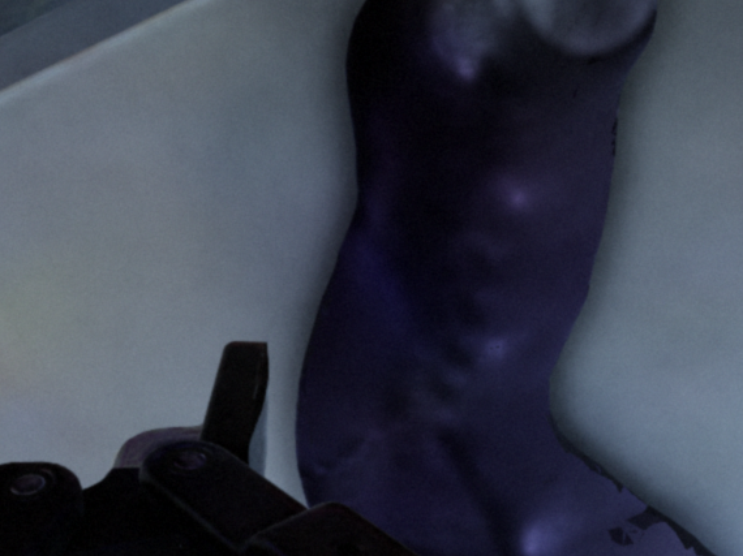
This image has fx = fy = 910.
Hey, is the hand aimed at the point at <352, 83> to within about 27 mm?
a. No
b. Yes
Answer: a
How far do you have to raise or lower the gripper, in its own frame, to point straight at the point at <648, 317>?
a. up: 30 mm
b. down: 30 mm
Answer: b
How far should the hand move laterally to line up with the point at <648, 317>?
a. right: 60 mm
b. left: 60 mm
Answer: a
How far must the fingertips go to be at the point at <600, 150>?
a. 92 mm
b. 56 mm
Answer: a
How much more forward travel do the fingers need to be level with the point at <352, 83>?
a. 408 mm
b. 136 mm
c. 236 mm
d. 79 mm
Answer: d
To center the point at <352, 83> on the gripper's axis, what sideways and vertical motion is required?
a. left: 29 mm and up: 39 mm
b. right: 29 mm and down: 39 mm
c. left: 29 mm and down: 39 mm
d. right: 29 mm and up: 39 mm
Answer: a
